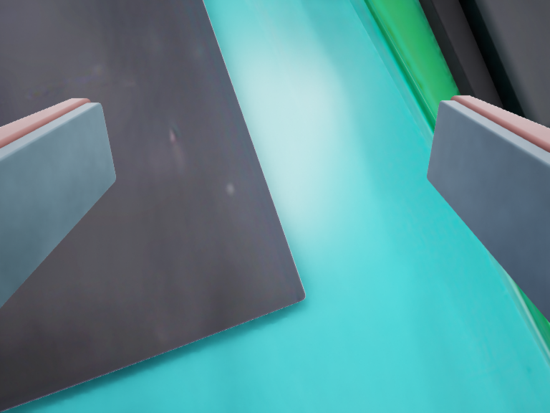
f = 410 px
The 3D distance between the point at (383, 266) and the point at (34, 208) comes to 6.0 inches.
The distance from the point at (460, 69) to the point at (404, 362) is 5.0 inches.
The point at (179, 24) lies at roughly 8.3 inches from the camera.
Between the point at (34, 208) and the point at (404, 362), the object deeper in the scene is the point at (404, 362).
